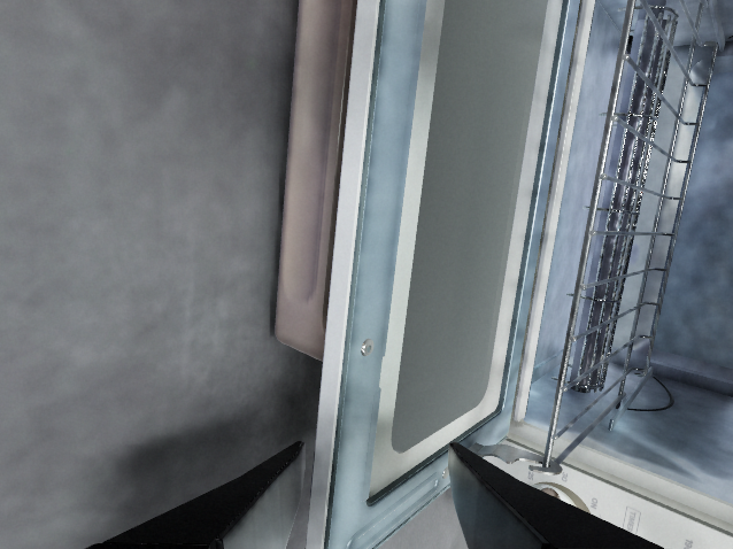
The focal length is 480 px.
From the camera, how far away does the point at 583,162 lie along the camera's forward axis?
352 mm

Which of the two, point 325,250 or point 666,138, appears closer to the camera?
point 325,250

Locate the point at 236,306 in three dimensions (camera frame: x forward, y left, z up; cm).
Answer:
(16.4, 4.4, -1.1)

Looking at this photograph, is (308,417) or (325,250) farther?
(308,417)

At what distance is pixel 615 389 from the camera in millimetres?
360

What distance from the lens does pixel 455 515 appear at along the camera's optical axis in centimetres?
35.4

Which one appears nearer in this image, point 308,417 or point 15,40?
point 15,40

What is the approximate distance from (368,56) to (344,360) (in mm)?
87

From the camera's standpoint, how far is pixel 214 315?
0.16 metres

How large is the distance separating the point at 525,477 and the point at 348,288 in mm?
200

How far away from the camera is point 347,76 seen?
142 mm

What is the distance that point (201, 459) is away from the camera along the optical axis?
0.541 feet

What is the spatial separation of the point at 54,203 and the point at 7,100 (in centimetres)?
2.4

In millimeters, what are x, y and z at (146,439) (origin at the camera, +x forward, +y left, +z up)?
(147, 67, -50)

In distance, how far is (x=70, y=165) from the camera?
117mm

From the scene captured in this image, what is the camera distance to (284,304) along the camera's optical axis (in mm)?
164

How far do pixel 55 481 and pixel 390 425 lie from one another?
0.347 ft
